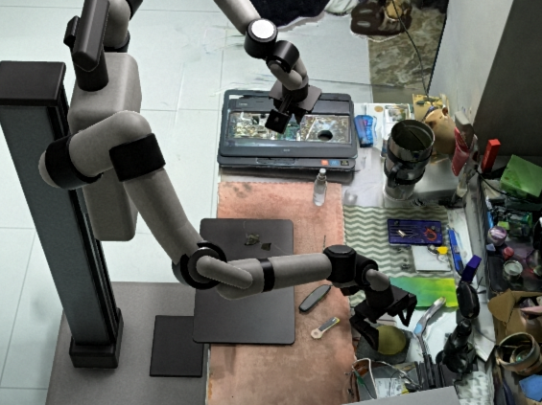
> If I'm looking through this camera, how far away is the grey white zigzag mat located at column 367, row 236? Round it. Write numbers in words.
One hundred ninety centimetres
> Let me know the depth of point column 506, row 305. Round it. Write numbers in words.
One hundred sixty-one centimetres
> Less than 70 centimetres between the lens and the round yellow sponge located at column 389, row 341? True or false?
False
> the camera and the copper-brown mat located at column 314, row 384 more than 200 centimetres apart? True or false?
False
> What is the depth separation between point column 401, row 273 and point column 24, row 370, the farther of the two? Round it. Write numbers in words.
Sixty-three centimetres
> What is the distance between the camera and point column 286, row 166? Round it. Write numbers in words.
One hundred ninety-nine centimetres
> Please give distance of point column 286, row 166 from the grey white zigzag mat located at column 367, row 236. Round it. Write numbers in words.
Twenty-seven centimetres
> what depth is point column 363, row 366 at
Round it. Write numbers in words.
One hundred sixty-nine centimetres
